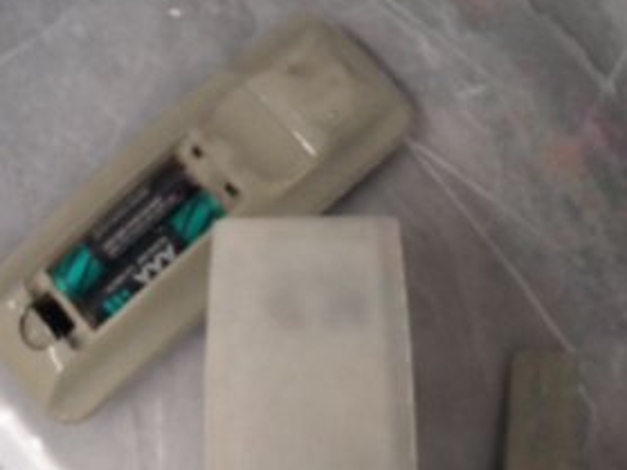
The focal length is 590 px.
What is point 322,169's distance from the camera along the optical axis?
0.152 metres

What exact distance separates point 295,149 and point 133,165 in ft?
0.139

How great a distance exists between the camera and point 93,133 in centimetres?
16.7

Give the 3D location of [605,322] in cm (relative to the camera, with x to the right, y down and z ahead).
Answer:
(9.3, 2.6, 16.9)

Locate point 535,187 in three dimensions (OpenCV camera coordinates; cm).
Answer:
(6.9, -1.6, 17.4)

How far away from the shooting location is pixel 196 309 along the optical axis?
0.476 feet

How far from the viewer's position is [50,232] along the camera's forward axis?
14.5cm

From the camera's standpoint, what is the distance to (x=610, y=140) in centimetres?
18.0

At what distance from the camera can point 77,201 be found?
0.482 feet

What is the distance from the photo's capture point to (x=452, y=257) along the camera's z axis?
16.8 cm

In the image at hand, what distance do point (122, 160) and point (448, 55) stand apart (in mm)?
105

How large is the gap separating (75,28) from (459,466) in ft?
0.595

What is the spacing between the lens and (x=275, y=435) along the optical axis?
6.6 centimetres

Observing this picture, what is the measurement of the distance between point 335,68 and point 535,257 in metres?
0.082

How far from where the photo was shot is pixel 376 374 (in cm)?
6.9

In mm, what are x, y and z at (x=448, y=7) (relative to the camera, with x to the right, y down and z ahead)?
(45, -76, 182)
